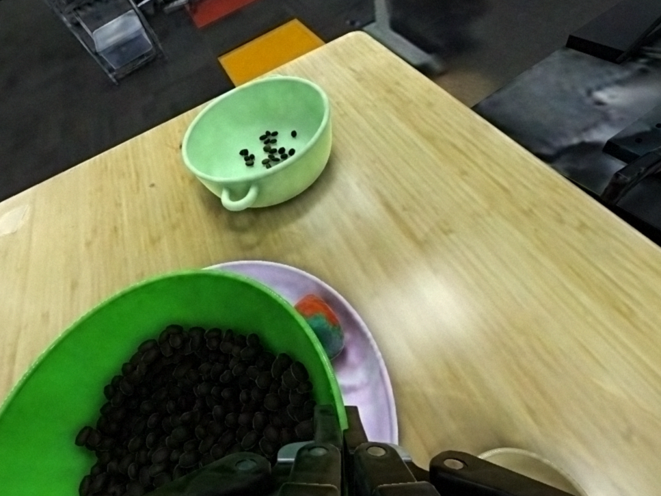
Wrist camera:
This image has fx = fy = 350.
Which way should the end effector shift to line up with the light green bowl at column 275, row 108, left or right?
=> left
How far in front of the end effector tip, along its axis, is the light green bowl at column 275, row 108? No need to be exact.
=> 0.25m
In the robot's wrist image, does the tool tip move up or down to aim at the light green bowl at column 275, row 108?
=> up
